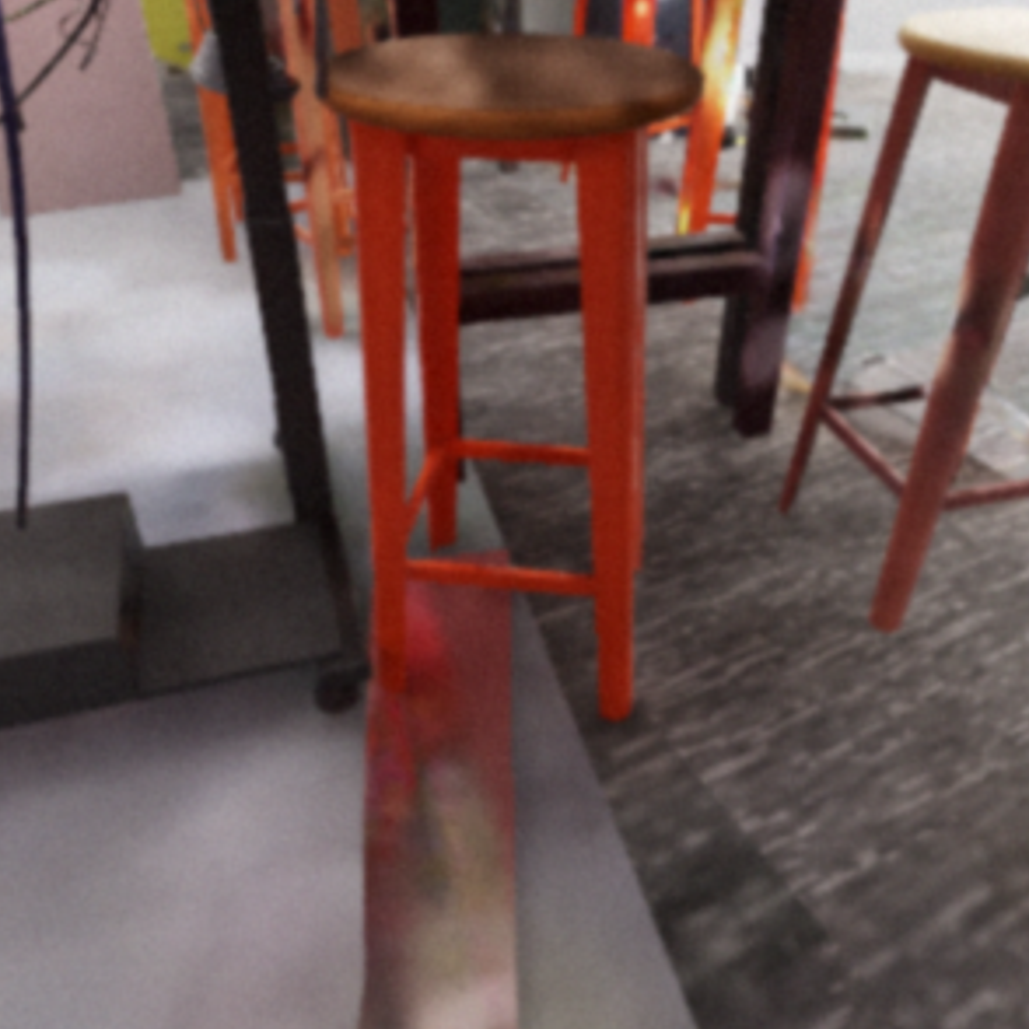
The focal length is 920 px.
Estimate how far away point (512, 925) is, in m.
0.84
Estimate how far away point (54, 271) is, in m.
2.09
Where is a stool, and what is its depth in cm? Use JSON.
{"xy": [561, 120], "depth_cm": 66.8}
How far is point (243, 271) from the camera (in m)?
2.11
